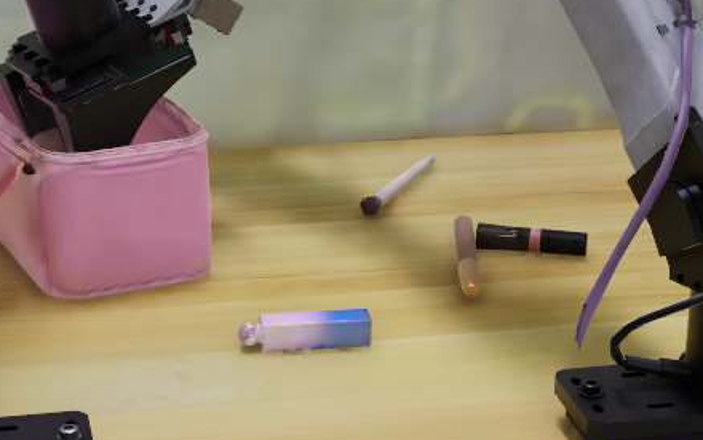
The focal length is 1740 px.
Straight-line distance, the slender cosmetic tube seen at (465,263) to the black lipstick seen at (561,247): 84 millimetres.
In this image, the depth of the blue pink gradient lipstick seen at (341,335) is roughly 1079 millimetres.
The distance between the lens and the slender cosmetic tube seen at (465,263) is 1182 millimetres.
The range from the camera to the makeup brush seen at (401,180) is 1356 millimetres.
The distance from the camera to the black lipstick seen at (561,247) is 1226 millimetres.
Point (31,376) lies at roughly 1041 millimetres from the camera.
